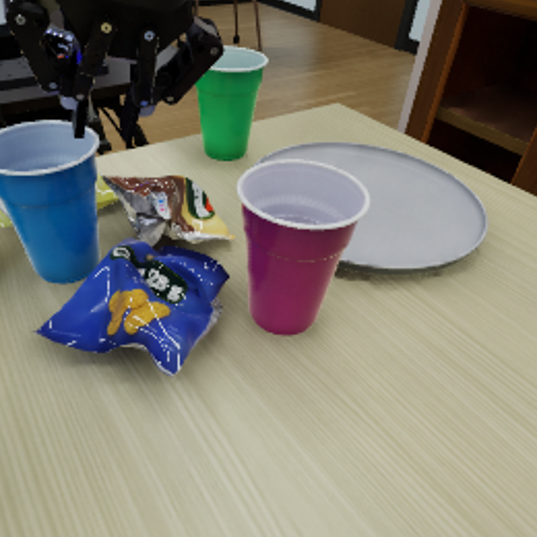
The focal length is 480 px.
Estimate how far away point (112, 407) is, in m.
0.33
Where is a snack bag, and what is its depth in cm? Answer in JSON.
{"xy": [166, 203], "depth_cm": 42.6}
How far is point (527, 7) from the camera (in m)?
1.13
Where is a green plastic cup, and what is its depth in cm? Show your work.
Position in the image: (228, 133)
Edge pixels: (212, 158), (238, 47)
Size in the image = √((238 - 212)² + (158 - 47)²) = 114 px
True size ≈ 13.9 cm
Distance = focal length × true size / size in the image = 480 × 13.9 / 114 = 58.5 cm
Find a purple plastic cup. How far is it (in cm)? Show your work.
Position in the image: (298, 213)
Edge pixels: (300, 159), (315, 321)
Size in the image = √((315 - 300)² + (321 - 159)²) = 163 px
True size ≈ 12.8 cm
Distance = focal length × true size / size in the image = 480 × 12.8 / 163 = 37.7 cm
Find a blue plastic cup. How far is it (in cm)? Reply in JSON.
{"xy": [62, 176], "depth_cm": 35.0}
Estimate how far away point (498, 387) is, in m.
0.36
